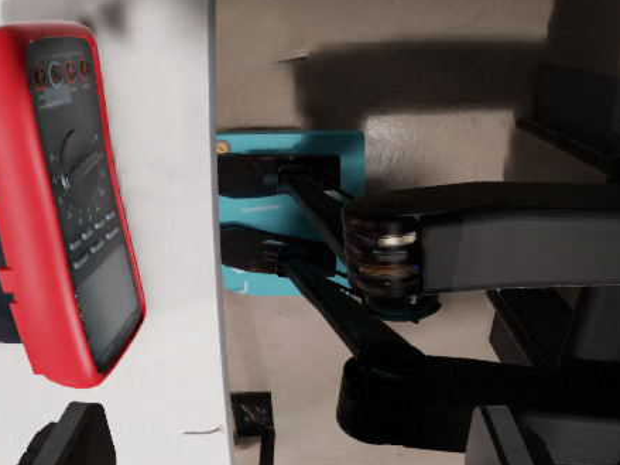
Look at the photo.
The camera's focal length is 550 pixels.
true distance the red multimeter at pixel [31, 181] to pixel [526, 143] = 103.3 cm
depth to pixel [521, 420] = 63.5 cm
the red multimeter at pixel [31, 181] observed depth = 23.5 cm
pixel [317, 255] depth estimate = 107.4 cm
